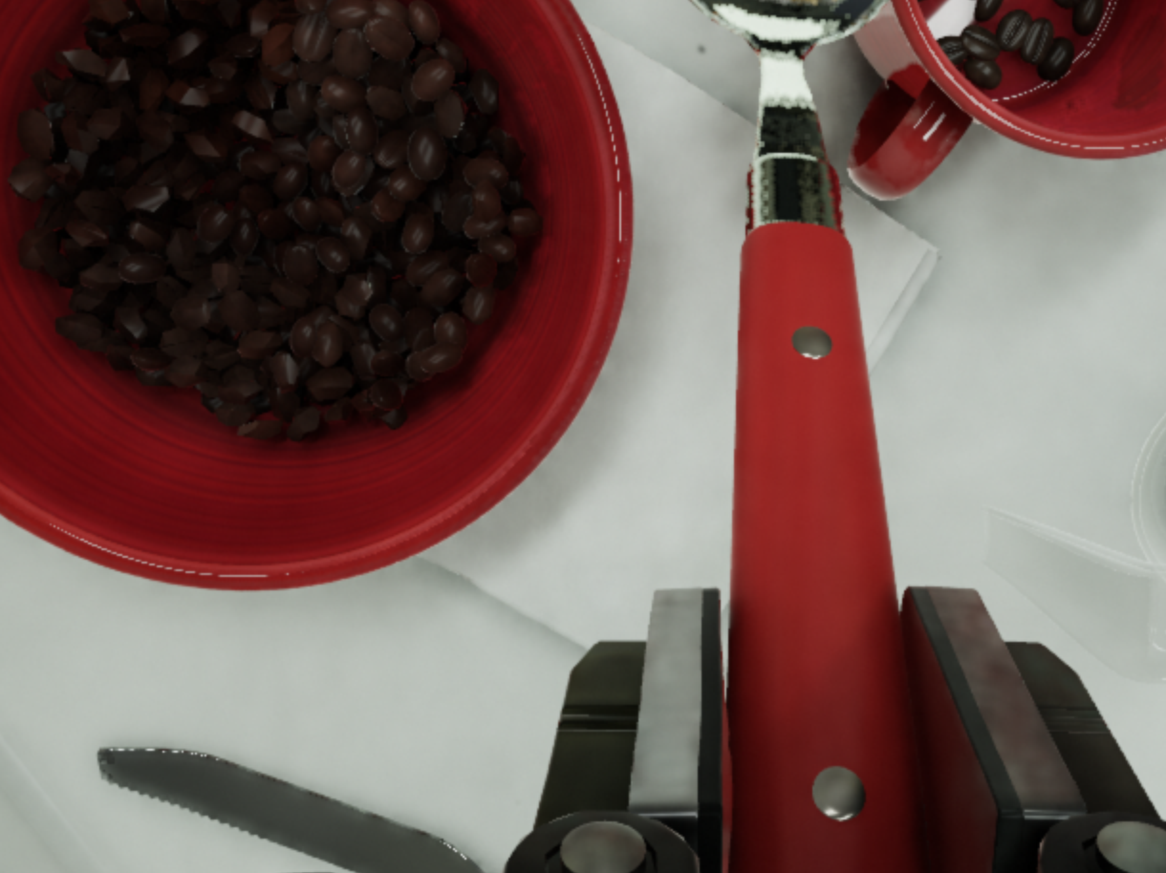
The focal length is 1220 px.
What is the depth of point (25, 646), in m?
0.326
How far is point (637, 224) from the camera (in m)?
0.313
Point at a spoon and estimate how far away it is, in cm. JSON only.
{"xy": [828, 770], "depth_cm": 10.3}
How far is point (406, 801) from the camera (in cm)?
34.6
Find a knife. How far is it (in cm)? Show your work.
Location: (272, 820)
Edge pixels: (287, 847), (309, 789)
Apparent size = √((309 − 287)² + (847 − 789)²) = 62 px
Real size ≈ 1.7 cm
Depth = focal length × real size / apparent size = 1220 × 1.7 / 62 = 33.5 cm
